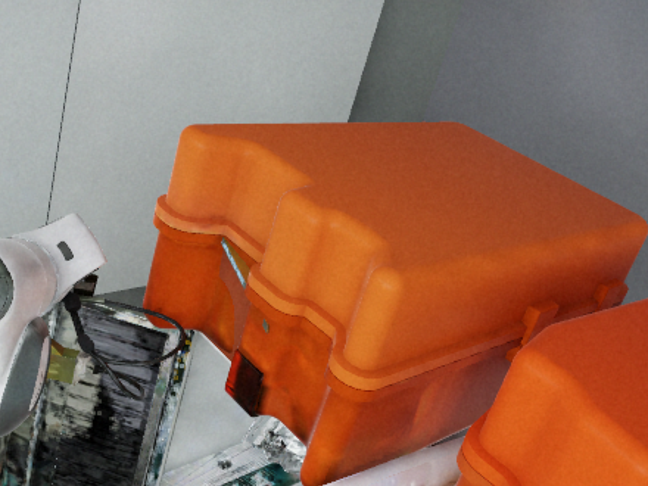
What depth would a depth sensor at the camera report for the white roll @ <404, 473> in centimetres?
I'd say 72.6 cm.
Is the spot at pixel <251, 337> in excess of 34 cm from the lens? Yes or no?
yes
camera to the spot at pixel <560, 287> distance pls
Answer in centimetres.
I'd estimate 84.8 cm.
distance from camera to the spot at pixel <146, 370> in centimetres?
The spot at pixel <146, 370> sits about 102.4 cm away.
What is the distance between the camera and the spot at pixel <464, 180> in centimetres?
Maybe 89.5 cm.
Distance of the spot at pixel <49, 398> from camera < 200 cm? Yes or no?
yes
